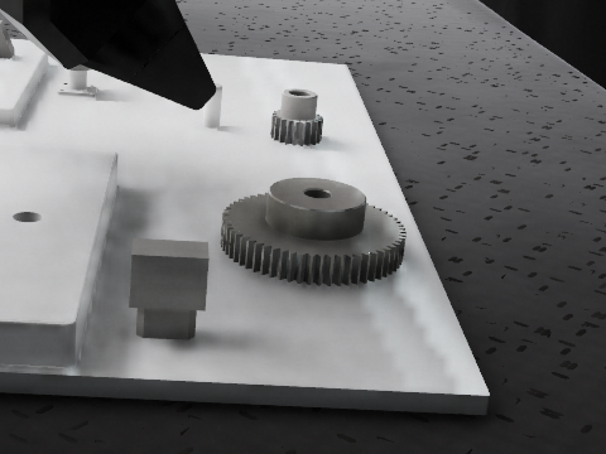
camera to the small grey gear located at (293, 115) distance pls
Roughly is fine. Tell me briefly.
Answer:
Its depth is about 21 in.
Is the grey block plug located at (157, 274) in excess of 9 in from the lens? Answer yes or no.
Answer:
Yes.
Compute the depth difference, the large grey gear located at (293, 209) minus point (116, 367). Roughly is fine. Tell me briefly.
Answer:
My estimate is 3 in.
So how far away from us is point (395, 208) in this picture? Roughly is fine. Tell me briefly.
Answer:
Around 18 in.
Please compute the straight-line distance between the grey block plug located at (157, 274) and the small grey gear located at (293, 115). Roughly is fine. Tell me briefly.
Answer:
Roughly 8 in.
Camera-to-point (77, 201) range? Roughly is fine. Tell me briefly.
Answer:
16 in, roughly.
Could you estimate how far point (474, 404) is from the camera? Roughly is fine. Tell me briefly.
Answer:
Approximately 13 in.
Distance of point (258, 209) from the lens? Roughly is fine. Tell me briefly.
Answer:
I'd estimate 16 in.
